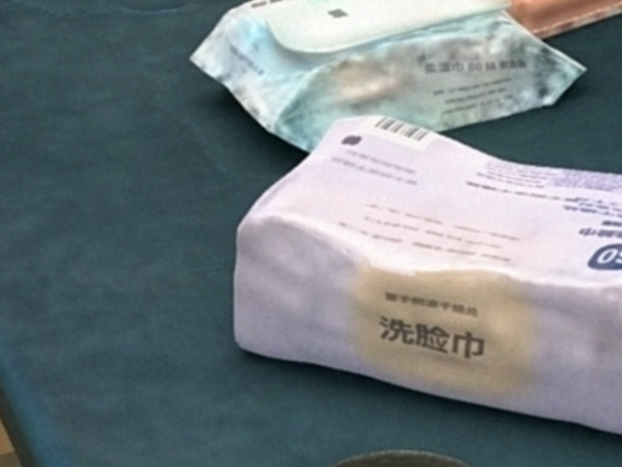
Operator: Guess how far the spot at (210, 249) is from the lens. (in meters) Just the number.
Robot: 1.51
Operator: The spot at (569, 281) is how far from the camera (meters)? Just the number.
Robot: 1.33
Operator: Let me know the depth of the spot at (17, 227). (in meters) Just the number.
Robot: 1.54
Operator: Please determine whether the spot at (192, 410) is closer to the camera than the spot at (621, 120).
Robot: yes
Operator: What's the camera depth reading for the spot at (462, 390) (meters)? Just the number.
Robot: 1.37
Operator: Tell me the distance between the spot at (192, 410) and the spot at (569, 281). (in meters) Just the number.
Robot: 0.18
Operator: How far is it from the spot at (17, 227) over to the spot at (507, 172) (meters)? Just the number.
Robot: 0.27
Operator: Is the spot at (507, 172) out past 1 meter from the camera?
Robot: yes
